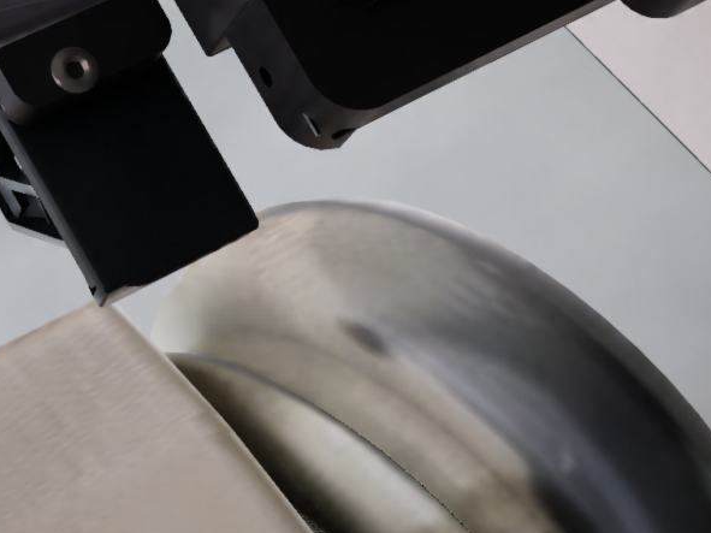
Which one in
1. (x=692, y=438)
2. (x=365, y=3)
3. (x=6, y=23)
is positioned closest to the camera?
(x=6, y=23)

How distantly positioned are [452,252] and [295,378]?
0.032 metres

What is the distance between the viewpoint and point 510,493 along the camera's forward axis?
20.64 inches

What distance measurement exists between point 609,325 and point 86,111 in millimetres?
179

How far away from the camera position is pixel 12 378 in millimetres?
514

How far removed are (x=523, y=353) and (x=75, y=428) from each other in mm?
72

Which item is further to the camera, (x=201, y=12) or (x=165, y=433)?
(x=165, y=433)

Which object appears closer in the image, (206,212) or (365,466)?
(206,212)

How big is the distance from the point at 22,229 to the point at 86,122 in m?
0.069

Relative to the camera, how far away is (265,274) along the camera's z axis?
544 mm

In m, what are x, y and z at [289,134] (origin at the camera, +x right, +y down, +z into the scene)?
(-0.007, -0.014, 0.362)

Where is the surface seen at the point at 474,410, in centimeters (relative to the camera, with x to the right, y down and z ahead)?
(1.9, 2.2, 52.2)

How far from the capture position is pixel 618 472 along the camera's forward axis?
52.0cm

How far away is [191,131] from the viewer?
374mm

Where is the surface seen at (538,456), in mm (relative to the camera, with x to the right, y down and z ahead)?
(28, 29, 519)

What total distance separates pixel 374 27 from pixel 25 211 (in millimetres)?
99

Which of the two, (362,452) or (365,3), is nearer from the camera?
(365,3)

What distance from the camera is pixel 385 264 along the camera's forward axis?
0.535 m

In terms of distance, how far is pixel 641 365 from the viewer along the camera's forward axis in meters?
0.531

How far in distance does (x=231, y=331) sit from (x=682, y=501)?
81mm

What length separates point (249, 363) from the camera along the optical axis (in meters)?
0.539

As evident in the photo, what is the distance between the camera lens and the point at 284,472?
1.718 ft

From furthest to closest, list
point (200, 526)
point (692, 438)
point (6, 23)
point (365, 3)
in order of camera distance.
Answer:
1. point (692, 438)
2. point (200, 526)
3. point (365, 3)
4. point (6, 23)
